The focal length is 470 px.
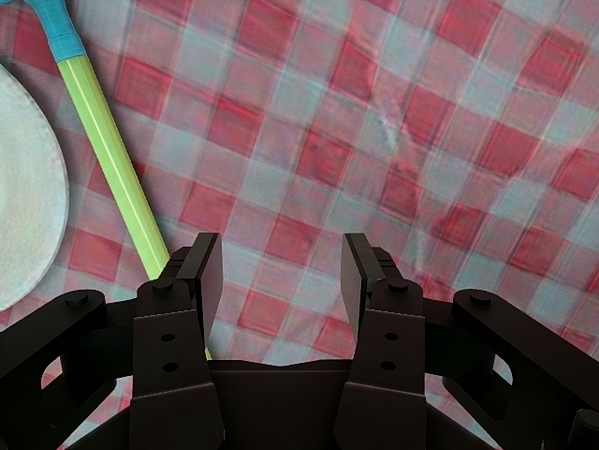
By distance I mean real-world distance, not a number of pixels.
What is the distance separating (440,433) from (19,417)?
7.5 centimetres

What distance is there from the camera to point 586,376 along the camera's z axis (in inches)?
3.37

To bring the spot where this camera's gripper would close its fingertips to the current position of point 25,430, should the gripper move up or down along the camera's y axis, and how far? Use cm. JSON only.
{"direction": "down", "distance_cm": 2.6}

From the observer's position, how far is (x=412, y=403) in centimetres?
6.7

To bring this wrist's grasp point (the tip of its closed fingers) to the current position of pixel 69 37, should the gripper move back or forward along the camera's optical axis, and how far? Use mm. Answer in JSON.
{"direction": "forward", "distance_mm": 113}

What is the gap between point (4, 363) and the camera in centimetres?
8.6

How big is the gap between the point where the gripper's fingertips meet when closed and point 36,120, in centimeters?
21.4

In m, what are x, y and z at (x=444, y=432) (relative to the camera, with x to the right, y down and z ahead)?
(0.023, 0.032, 0.074)

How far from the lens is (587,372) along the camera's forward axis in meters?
0.087

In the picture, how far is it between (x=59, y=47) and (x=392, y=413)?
28.3 cm

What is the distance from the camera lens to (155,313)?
0.104 m

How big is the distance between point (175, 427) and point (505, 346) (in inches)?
2.66

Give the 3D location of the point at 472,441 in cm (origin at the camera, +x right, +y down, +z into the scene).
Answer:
(2.6, 3.3, 7.2)

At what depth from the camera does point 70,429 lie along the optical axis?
102 mm

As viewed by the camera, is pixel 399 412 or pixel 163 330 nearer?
pixel 399 412

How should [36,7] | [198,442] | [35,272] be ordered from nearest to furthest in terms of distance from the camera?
[198,442] < [36,7] < [35,272]

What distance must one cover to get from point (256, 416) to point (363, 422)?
20mm

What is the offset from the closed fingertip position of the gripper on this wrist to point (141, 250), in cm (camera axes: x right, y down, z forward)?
(-9.7, 0.3, 15.2)

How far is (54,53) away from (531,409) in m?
0.292

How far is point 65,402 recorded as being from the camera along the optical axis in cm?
10.5

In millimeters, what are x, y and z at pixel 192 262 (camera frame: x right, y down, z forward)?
(-30, 10, 132)

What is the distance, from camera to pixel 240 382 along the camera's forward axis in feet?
0.276

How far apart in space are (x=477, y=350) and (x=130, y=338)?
0.266 ft

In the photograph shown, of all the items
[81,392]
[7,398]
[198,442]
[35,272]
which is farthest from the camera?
[35,272]

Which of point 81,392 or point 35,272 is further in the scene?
point 35,272

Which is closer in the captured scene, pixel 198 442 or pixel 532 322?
pixel 198 442

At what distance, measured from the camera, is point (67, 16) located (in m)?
0.272
